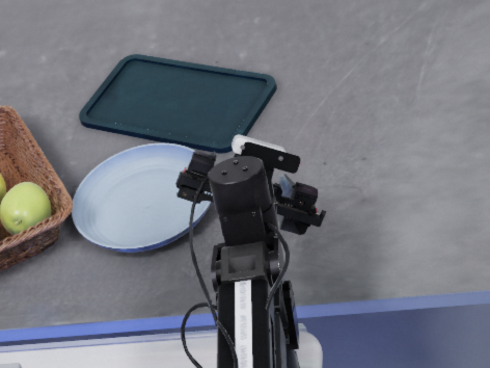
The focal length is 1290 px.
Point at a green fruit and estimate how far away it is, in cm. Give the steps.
Position in the image: (32, 199)
Opposite edges: (0, 218), (46, 194)
Size in pixels = √((46 − 0)² + (218 − 194)²) = 52 px
Physical size ≈ 6.9 cm
Depth = focal length × physical size ÷ size in pixels = 1290 × 6.9 ÷ 52 = 171.2 cm
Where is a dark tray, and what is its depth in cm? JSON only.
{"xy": [180, 89], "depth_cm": 190.5}
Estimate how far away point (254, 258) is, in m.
1.33
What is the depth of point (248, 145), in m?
1.42
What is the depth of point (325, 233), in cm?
162.4
